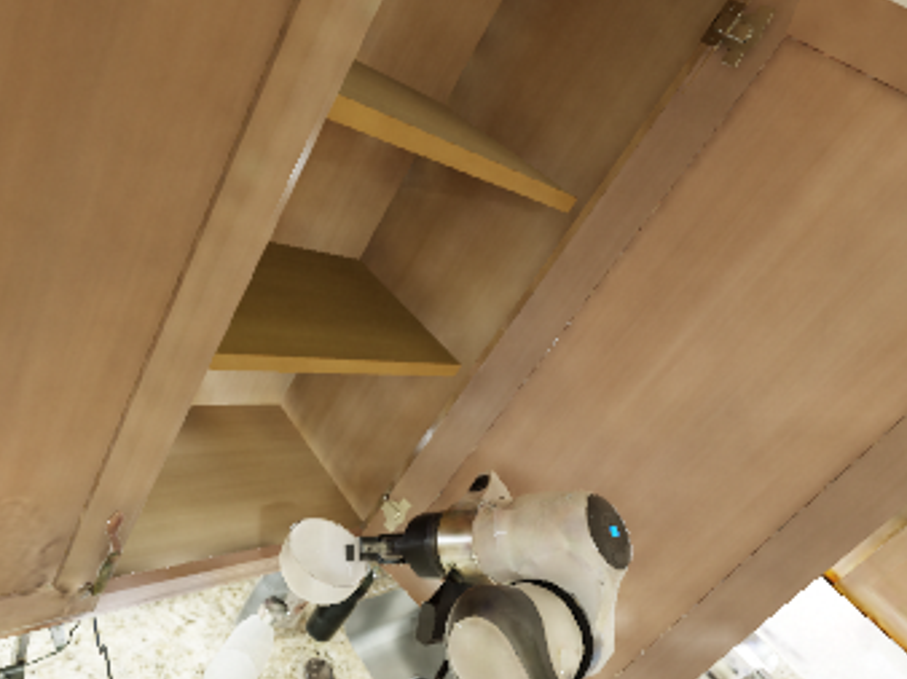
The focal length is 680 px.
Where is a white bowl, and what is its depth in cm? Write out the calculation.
Position in the image: (315, 562)
Edges: (284, 543), (361, 582)
Size in the image = sqrt((361 - 284)^2 + (582 - 543)^2) = 86 px
Physical size ≈ 10.8 cm
Depth = focal length * physical size / size in the image = 680 * 10.8 / 86 = 85.4 cm
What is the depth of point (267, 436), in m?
1.12
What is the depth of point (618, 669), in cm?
84.1
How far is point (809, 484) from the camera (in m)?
0.70
